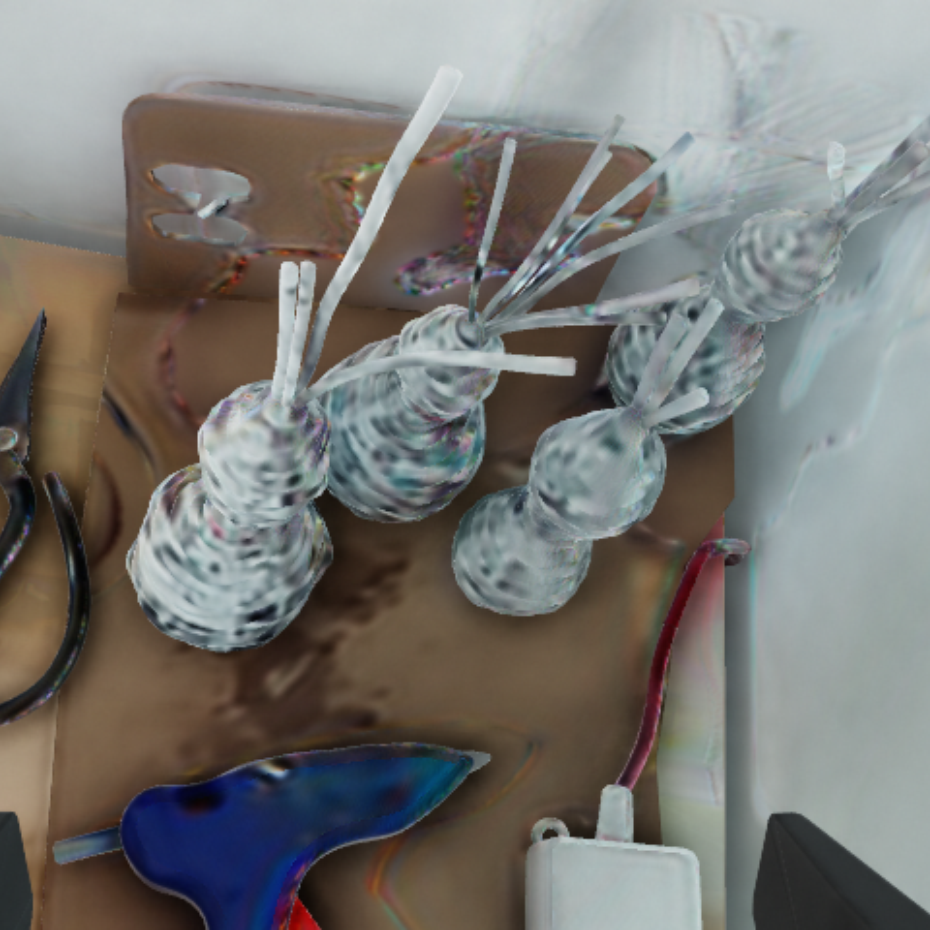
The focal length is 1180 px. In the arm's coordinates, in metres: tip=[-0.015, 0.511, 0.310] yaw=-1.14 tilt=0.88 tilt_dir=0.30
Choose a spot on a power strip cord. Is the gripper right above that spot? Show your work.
Power strip cord: at (642, 752)
Spot straight below the gripper: (257, 921)
Offset right in the picture ≈ 0.130 m
Offset up in the picture ≈ 0.054 m
Picture right, in the arm's axes = (cos(yaw), sin(yaw)) = (cos(-1.14), sin(-1.14)) = (0.418, -0.909)
Picture up, in the arm's axes = (-sin(yaw), cos(yaw)) = (0.909, 0.418)
Move = offset right × picture right + offset up × picture up = 0.130 × (0.418, -0.909) + 0.054 × (0.909, 0.418) = (0.103, -0.096) m
New position = tip + move = (-0.015, 0.511) + (0.103, -0.096) = (0.088, 0.415) m
Distance to move = √(0.103² + (-0.096)²) = 0.141 m
Lined up (within 0.02 m)? 0.141 ≥ 0.02, so no
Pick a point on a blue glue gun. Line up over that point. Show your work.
Blue glue gun: at (186, 836)
Spot straight below the gripper: (257, 921)
Offset right in the picture ≈ -0.022 m
Offset up in the picture ≈ 0.024 m
Picture right, in the arm's axes = (cos(yaw), sin(yaw)) = (cos(-1.14), sin(-1.14)) = (0.418, -0.909)
Picture up, in the arm's axes = (-sin(yaw), cos(yaw)) = (0.909, 0.418)
Move = offset right × picture right + offset up × picture up = -0.022 × (0.418, -0.909) + 0.024 × (0.909, 0.418) = (0.013, 0.030) m
New position = tip + move = (-0.015, 0.511) + (0.013, 0.030) = (-0.002, 0.541) m
Distance to move = √(0.013² + 0.030²) = 0.033 m
Already lined up (within 0.02 m)? 0.033 ≥ 0.02, so no
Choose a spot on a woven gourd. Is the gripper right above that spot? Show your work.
Woven gourd: at (217, 520)
Spot straight below the gripper: (257, 921)
Offset right in the picture ≈ -0.019 m
Offset up in the picture ≈ 0.115 m
Picture right, in the arm's axes = (cos(yaw), sin(yaw)) = (cos(-1.14), sin(-1.14)) = (0.418, -0.909)
Picture up, in the arm's axes = (-sin(yaw), cos(yaw)) = (0.909, 0.418)
Move = offset right × picture right + offset up × picture up = -0.019 × (0.418, -0.909) + 0.115 × (0.909, 0.418) = (0.097, 0.065) m
New position = tip + move = (-0.015, 0.511) + (0.097, 0.065) = (0.082, 0.576) m
Distance to move = √(0.097² + 0.065²) = 0.117 m
Lined up (within 0.02 m)? 0.117 ≥ 0.02, so no
